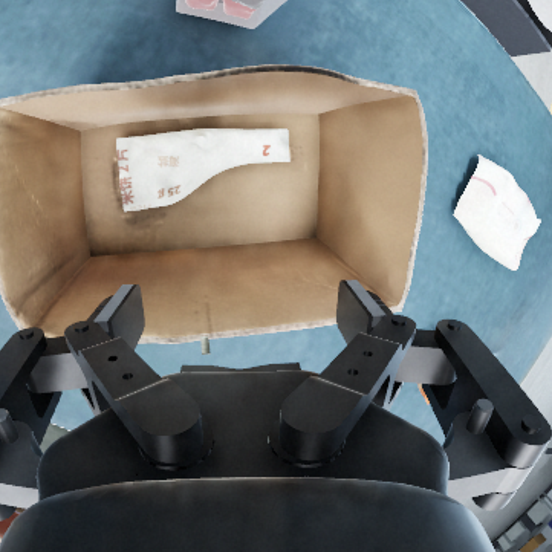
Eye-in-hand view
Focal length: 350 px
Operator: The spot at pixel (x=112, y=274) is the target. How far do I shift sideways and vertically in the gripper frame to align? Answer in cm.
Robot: Left by 10.1 centimeters, then down by 2.8 centimeters
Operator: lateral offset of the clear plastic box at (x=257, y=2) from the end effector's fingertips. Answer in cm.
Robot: Right by 1.4 centimeters
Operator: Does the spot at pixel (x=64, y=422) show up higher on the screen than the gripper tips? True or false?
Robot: False
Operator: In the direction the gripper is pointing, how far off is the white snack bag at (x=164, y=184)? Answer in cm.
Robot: 14.7 centimeters
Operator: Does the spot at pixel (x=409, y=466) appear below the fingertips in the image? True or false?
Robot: True
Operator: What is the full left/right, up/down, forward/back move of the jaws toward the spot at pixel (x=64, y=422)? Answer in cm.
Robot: Left by 22.4 centimeters, then down by 24.8 centimeters, then forward by 15.1 centimeters
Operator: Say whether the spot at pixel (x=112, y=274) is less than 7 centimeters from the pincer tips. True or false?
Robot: False
